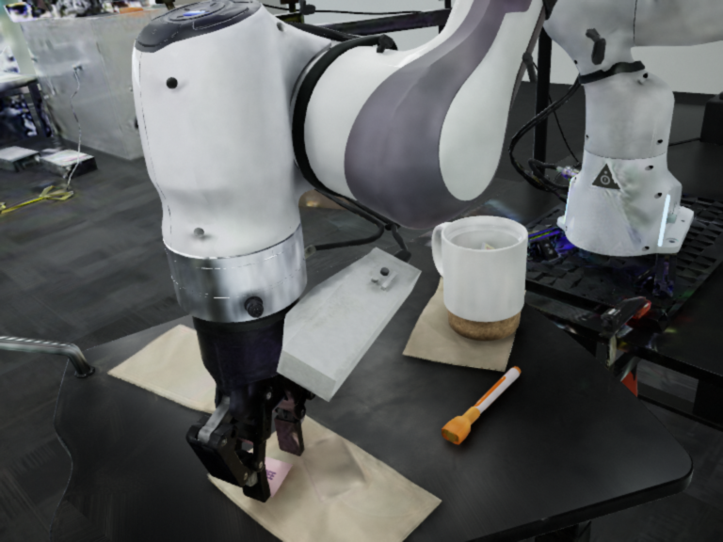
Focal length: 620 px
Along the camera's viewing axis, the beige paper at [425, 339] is 672 mm out.
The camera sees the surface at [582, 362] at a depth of 626 mm.
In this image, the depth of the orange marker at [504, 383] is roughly 592 mm.
